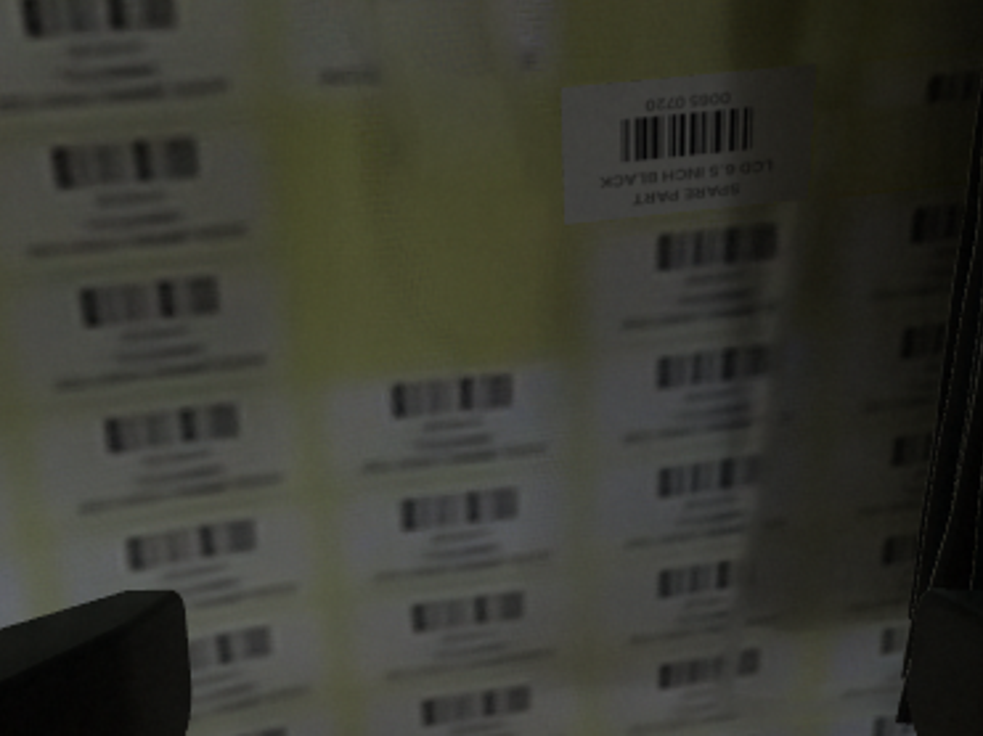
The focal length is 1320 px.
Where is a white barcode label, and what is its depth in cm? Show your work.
Location: (655, 173)
Endpoints: (561, 156), (813, 132)
Span in pixels = sqrt((813 - 561)^2 + (156 - 132)^2) = 253 px
Physical span ≈ 3.9 cm
Depth = focal length * physical span / span in pixels = 1320 * 3.9 / 253 = 20.3 cm
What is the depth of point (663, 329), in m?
0.211
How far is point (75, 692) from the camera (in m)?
0.076
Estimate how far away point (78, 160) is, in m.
0.183
